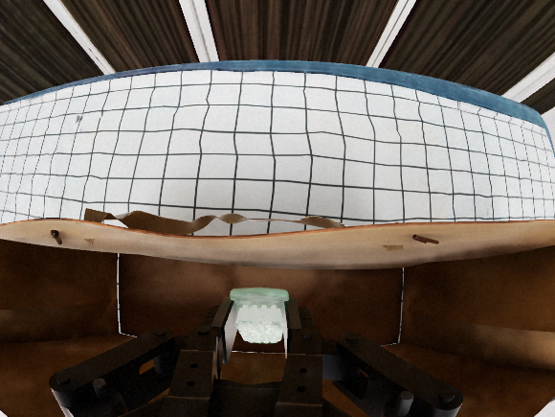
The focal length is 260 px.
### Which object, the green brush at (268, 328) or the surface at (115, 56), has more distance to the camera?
Out of the green brush at (268, 328) and the surface at (115, 56), the one further from the camera is the surface at (115, 56).

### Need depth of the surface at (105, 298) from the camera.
The range from the camera to the surface at (105, 298) is 24.0 centimetres.

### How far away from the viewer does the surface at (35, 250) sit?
Seen from the camera, the surface at (35, 250) lies at a depth of 16.8 centimetres.

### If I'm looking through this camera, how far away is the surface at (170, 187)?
Measured from the camera, the surface at (170, 187) is 33.5 centimetres away.

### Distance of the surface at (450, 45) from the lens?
From the viewpoint of this photo, the surface at (450, 45) is 53.4 centimetres away.

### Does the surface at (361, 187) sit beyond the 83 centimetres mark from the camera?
No.

